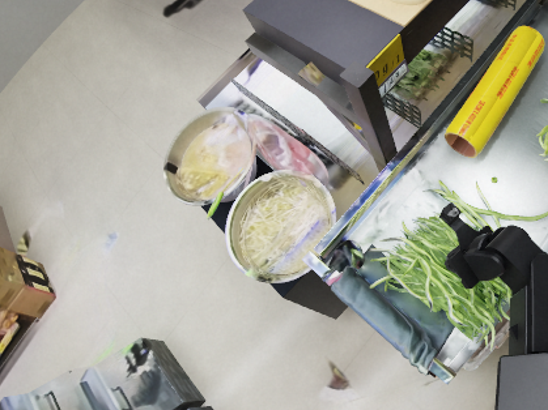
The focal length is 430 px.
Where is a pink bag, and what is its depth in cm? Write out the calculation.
Position in the image: (268, 137)
Edges: (274, 168), (295, 139)
Apparent span = sqrt((295 - 274)^2 + (168 - 139)^2) = 36 px
Real span ≈ 11.1 cm
Distance from the camera = focal length * real span / apparent span = 430 * 11.1 / 36 = 132.6 cm
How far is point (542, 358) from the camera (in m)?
0.47
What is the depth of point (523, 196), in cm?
87.5
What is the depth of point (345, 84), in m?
0.72
